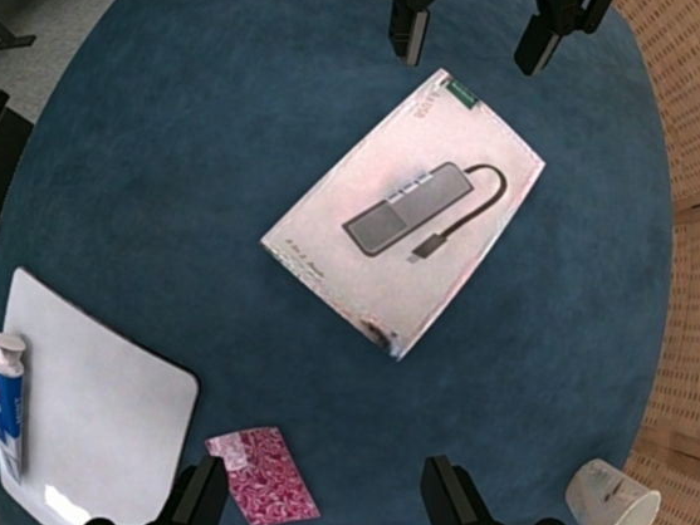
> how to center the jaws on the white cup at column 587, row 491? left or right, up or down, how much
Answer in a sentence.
Along its own axes, the gripper should go toward the white cup at column 587, row 491 by 21.7 cm right and 11.9 cm down.
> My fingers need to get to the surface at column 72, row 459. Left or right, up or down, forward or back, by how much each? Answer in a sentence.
My fingers reach the surface at column 72, row 459 once I move 22.2 cm left, 10.7 cm down and 6.5 cm forward.
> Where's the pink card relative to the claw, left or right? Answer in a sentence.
With respect to the fingers, the pink card is located on the left.
